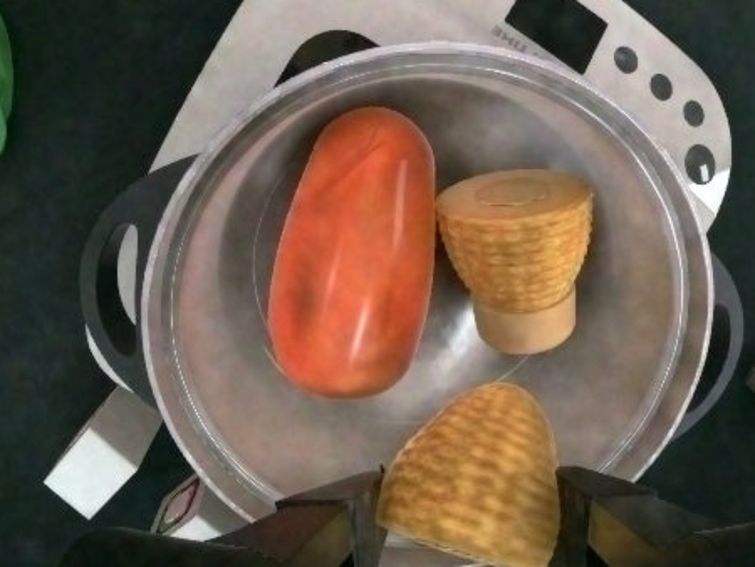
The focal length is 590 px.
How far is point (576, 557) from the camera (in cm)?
9.3
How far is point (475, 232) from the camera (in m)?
0.13
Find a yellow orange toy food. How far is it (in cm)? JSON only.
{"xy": [473, 488], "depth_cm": 9.7}
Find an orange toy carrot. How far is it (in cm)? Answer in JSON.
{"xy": [366, 220], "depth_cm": 12.0}
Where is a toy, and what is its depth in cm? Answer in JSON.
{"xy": [482, 227], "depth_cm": 12.4}
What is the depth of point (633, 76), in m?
0.17
